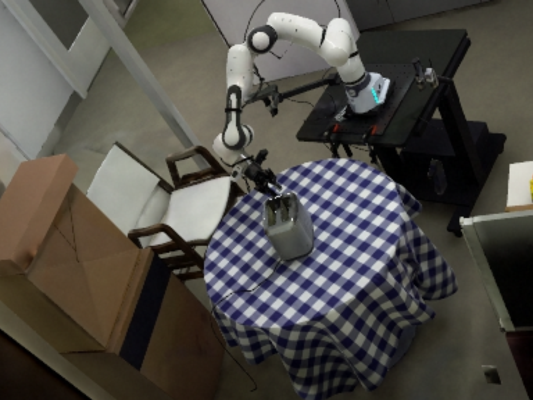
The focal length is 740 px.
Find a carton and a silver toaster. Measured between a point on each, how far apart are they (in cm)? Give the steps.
Carton: pixel (20, 239), depth ≈ 274.8 cm
Silver toaster: pixel (278, 224), depth ≈ 294.1 cm
Offset across the image ≈ 94.8 cm
Depth offset = 294.1 - 274.8 = 19.3 cm
Distance = √(offset across the image² + depth offset²) = √(94.8² + 19.3²) = 96.7 cm
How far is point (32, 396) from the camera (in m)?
3.262
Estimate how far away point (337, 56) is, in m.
2.998
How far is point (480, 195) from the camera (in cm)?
390.4
